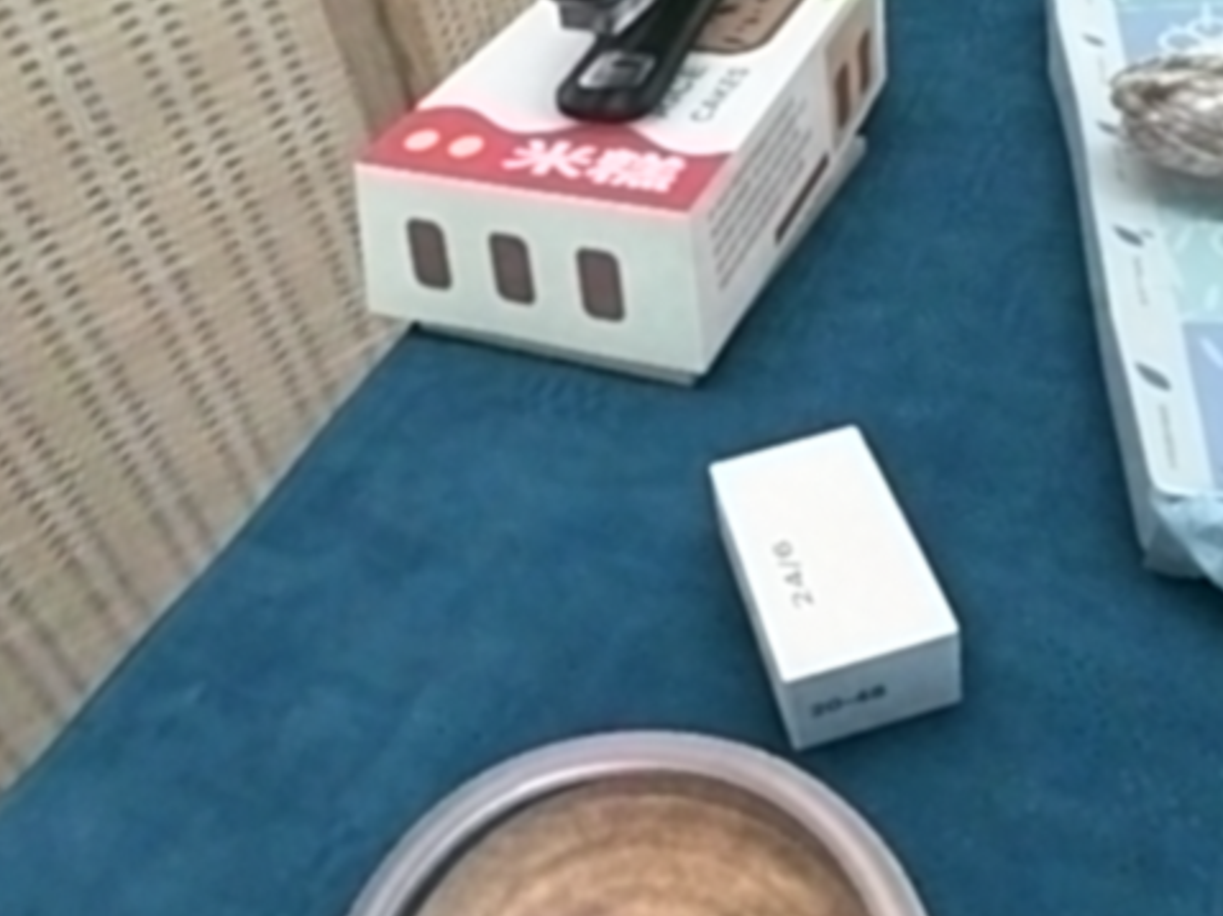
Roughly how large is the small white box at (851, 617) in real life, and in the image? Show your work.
Physical size ≈ 6.7 cm
Edges: (793, 443), (887, 724)
Size in the image = √((887 − 793)² + (724 − 443)²) = 296 px
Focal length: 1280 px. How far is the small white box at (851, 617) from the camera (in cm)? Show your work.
Distance from the camera = focal length × physical size ÷ size in the image = 1280 × 6.7 ÷ 296 = 29.0 cm
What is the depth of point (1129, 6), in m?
0.445
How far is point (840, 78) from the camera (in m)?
0.426
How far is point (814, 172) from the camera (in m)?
0.418
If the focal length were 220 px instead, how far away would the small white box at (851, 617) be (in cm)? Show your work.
Distance from the camera = focal length × physical size ÷ size in the image = 220 × 6.7 ÷ 296 = 5.0 cm
